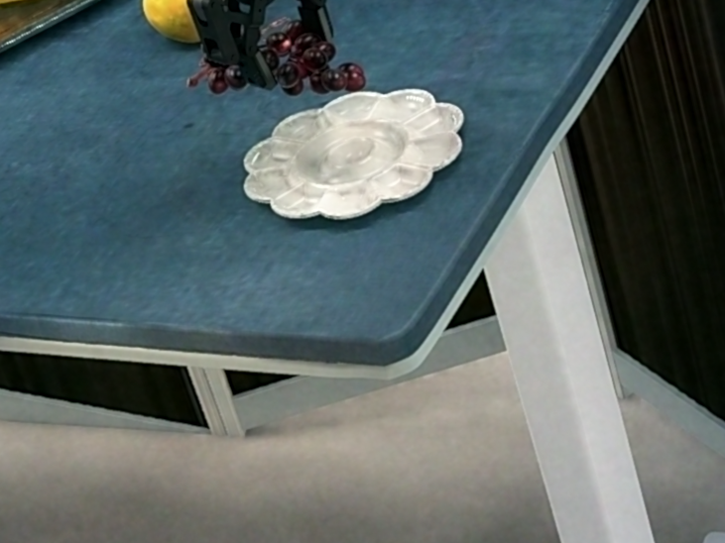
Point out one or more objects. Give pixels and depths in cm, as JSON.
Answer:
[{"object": "white flower-shaped plate", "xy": [292, 168], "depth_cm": 228.6}]

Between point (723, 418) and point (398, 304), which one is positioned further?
point (723, 418)

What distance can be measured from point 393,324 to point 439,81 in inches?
12.91

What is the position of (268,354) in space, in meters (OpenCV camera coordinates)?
(-0.069, 0.061, 2.144)

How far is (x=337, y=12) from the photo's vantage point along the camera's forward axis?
250.3cm

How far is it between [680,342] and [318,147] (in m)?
0.79

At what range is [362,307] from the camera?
83.75 inches

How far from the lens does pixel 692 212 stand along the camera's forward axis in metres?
2.83

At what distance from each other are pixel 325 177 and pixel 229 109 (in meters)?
0.17

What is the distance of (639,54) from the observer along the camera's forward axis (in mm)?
2760

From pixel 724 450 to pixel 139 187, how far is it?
904mm

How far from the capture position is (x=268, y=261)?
2.21 meters

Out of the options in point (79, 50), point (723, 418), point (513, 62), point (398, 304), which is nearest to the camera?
point (398, 304)

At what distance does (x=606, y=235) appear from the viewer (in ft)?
9.92

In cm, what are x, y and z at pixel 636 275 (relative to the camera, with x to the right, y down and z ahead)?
(28.0, 0.5, 301.1)

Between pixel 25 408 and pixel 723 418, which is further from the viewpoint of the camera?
pixel 25 408

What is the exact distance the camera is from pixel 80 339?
2224 millimetres

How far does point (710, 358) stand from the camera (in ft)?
9.70
